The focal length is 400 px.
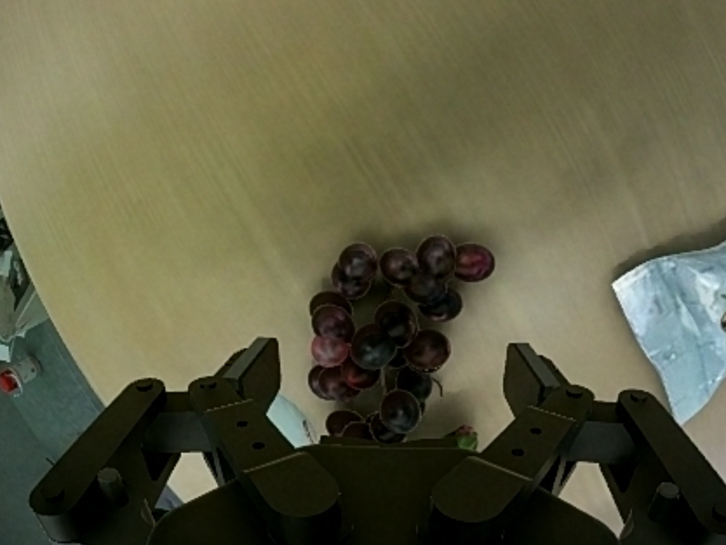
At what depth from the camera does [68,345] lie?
23.0 cm

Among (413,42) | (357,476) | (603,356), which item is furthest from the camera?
(603,356)

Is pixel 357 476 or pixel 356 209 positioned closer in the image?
pixel 357 476

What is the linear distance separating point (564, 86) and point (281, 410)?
0.237 metres

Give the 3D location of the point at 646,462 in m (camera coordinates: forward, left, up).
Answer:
(0.068, -0.063, -0.044)

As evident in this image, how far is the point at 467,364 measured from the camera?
0.691ft

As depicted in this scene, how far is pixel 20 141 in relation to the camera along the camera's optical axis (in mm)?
201

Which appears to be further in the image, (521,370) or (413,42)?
(413,42)

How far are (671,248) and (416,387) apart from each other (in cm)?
16.9

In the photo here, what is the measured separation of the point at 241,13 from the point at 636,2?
22.6 cm

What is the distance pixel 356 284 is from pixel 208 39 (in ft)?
0.504

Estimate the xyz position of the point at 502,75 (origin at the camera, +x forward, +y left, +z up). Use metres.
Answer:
(0.176, -0.069, 0.098)

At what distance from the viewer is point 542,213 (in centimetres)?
19.0

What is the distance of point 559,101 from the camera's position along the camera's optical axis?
17.6cm

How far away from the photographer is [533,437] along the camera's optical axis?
2.83 inches

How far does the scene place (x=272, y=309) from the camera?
0.211 m

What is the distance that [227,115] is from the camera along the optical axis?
0.624 ft
